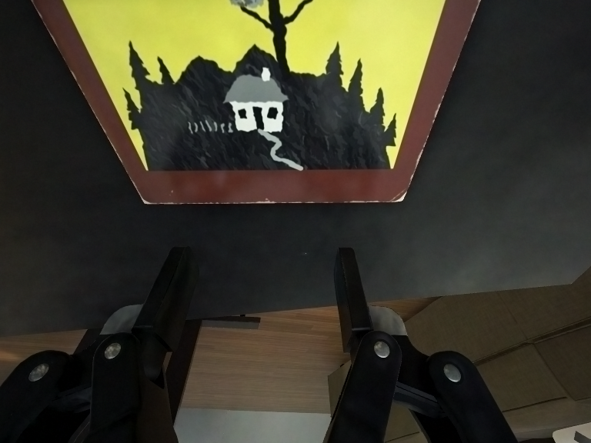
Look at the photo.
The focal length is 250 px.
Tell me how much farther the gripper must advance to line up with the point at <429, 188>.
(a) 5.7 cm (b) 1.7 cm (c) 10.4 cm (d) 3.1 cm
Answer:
(b)
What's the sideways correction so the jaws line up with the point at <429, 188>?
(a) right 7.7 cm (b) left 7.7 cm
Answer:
(a)
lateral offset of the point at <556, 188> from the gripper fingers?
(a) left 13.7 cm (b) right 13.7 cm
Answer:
(b)
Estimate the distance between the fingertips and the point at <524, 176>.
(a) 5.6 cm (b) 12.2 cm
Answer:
(b)
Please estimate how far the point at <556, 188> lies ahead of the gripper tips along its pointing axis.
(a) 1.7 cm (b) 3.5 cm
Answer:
(a)
